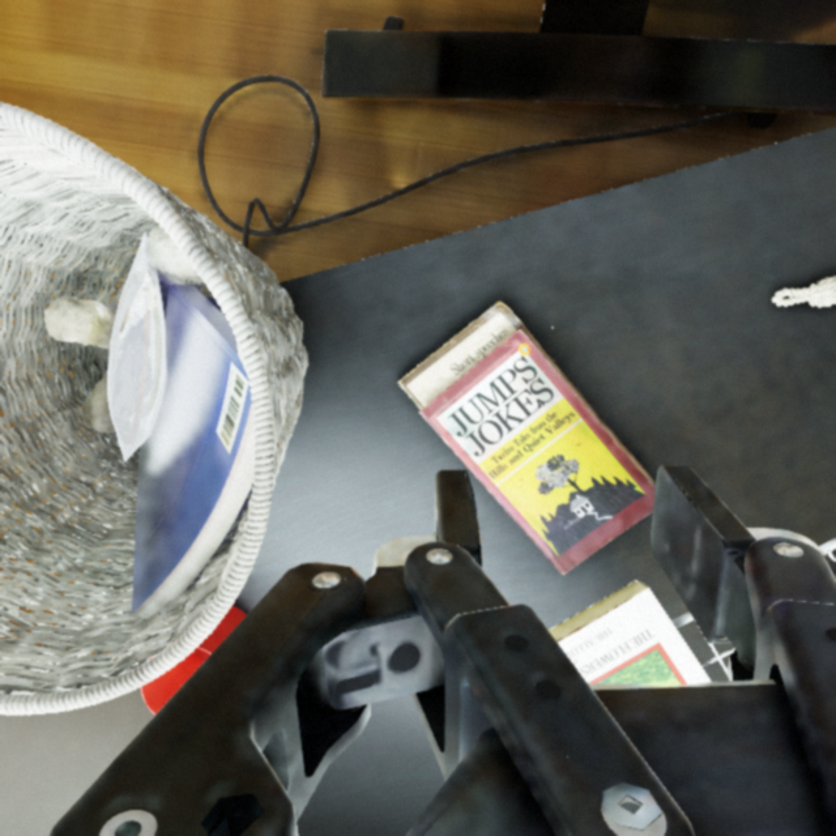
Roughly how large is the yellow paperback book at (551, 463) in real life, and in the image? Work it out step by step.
Actual span ≈ 17.7 cm
Endpoints: (471, 368), (614, 538)
Apparent span = sqrt((614 - 471)^2 + (538 - 368)^2) = 222 px
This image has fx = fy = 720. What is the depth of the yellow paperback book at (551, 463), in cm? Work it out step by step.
Distance = focal length * actual span / apparent span = 720 * 17.7 / 222 = 57.4 cm
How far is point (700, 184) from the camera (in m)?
0.542
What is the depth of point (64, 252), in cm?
50.8
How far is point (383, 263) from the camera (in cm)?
57.0
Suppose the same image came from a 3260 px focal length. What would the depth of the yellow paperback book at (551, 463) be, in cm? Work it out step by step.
Distance = focal length * actual span / apparent span = 3260 * 17.7 / 222 = 259.9 cm
